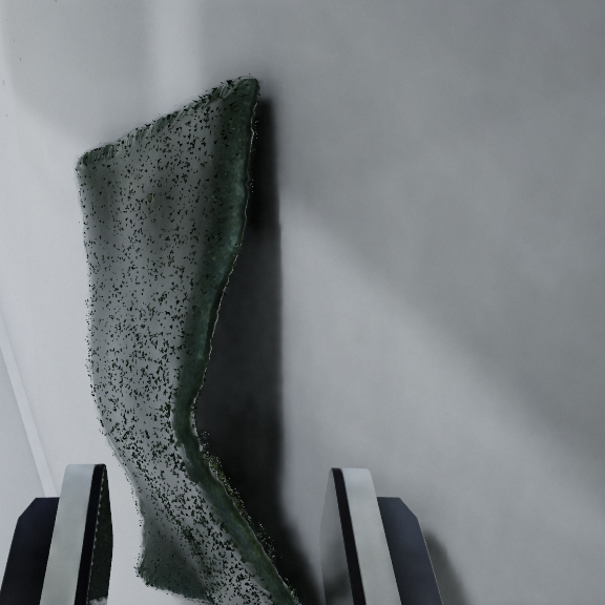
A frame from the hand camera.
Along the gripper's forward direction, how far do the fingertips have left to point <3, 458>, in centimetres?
23.0
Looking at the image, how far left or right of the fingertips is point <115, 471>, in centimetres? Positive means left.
+3.9
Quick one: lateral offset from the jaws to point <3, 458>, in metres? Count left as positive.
+0.119
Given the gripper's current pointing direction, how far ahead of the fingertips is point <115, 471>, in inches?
5.2
